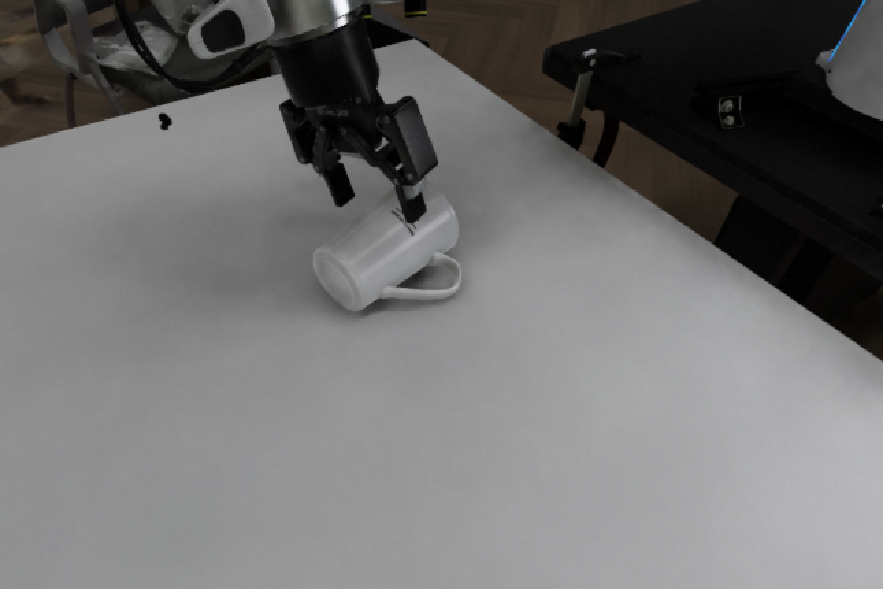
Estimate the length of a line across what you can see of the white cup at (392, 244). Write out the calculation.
True size ≈ 14.4 cm
Opposite edges: (313, 256), (458, 235)
Apparent size = sqrt((458 - 313)^2 + (256 - 235)^2) = 147 px
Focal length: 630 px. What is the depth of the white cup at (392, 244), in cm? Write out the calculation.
Depth = focal length * true size / apparent size = 630 * 14.4 / 147 = 61.7 cm
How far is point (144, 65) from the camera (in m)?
1.530
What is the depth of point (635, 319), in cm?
59.9
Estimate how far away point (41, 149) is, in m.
0.796
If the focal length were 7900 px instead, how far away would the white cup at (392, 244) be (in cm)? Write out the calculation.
Depth = focal length * true size / apparent size = 7900 * 14.4 / 147 = 773.9 cm
